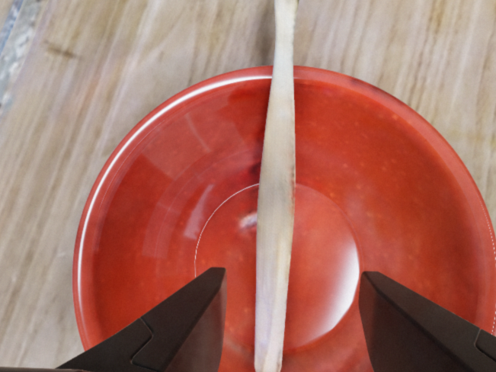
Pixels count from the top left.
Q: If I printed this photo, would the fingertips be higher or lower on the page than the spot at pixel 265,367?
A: Higher
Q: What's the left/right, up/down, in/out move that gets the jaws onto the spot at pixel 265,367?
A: 0.005m left, then 0.076m down, then 0.062m forward
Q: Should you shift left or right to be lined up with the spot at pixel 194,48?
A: Left
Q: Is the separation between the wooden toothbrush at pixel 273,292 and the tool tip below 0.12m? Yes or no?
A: Yes
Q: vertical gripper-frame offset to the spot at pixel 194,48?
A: 0.062m up
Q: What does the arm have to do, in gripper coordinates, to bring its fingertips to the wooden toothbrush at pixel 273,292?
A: 0.002m left, then 0.041m down, then 0.067m forward
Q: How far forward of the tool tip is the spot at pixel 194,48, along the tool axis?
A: About 0.158m
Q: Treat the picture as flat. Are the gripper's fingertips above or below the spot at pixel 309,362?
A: Above
